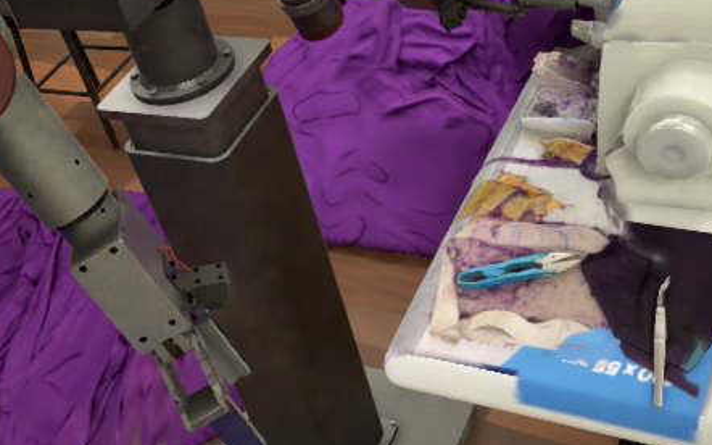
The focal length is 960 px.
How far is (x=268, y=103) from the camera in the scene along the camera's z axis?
4.017ft

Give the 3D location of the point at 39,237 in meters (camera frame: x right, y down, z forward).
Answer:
(-0.756, 0.036, 2.245)

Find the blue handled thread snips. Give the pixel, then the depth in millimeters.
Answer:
(493, 279), 965 millimeters

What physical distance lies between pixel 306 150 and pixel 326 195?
0.133 meters

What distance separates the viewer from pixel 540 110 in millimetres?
1148

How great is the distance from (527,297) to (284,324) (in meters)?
0.479

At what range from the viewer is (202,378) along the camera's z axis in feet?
6.076

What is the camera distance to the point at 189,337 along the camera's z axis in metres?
0.636

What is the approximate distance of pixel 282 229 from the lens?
129.8cm

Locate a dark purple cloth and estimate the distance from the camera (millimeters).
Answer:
[638, 245], 974 millimeters

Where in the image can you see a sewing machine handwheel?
(680, 152)

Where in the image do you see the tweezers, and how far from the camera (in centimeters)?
(658, 344), 87.1 centimeters

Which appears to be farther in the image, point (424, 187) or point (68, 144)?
point (424, 187)

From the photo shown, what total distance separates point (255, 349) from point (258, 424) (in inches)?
8.68

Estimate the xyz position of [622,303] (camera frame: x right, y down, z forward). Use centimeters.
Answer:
(25.2, 7.7, 92.2)

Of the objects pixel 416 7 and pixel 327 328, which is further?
pixel 327 328

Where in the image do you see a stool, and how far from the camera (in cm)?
(7, 18), 246.5 cm

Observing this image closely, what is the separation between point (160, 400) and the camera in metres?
1.825

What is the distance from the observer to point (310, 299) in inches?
54.91

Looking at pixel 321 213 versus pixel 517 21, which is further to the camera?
pixel 321 213

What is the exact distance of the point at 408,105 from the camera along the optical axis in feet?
6.877

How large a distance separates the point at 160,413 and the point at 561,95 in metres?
1.042
